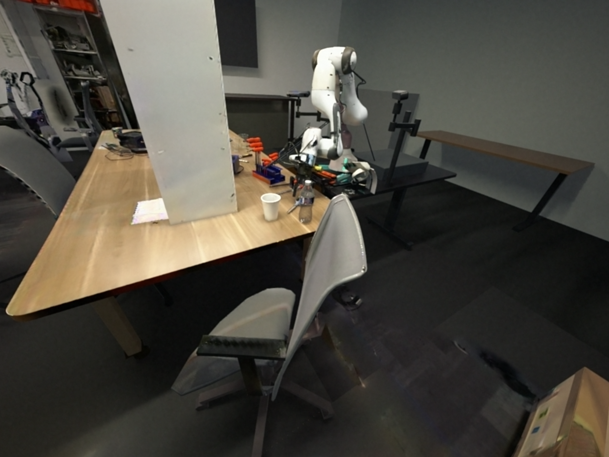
Along the camera's viewing axis, the white paper cup near [272, 208] is 101.7 centimetres out.
Relative to the camera, the clear plastic bottle near [308, 204] sits at a depth of 99.4 centimetres.
The estimated distance from the blue hex key stand near [276, 173] to the surface at [190, 191] is 63.0 centimetres.
Of the tall white panel near [180, 51] and the blue hex key stand near [276, 173], nearest the camera position is the tall white panel.
The surface at [190, 191] sits 94.6 centimetres from the camera.
From where the picture was taken, the surface at [328, 150] is about 111.9 centimetres away.
